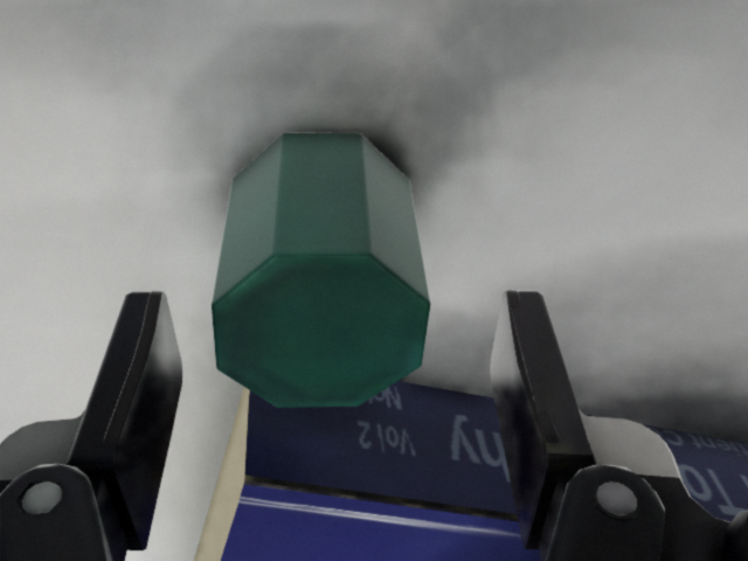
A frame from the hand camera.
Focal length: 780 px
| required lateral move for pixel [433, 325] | Right. |
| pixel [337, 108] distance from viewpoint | 0.153 m. |
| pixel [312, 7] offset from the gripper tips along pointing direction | 0.034 m. |
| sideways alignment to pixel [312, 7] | 0.004 m left. |
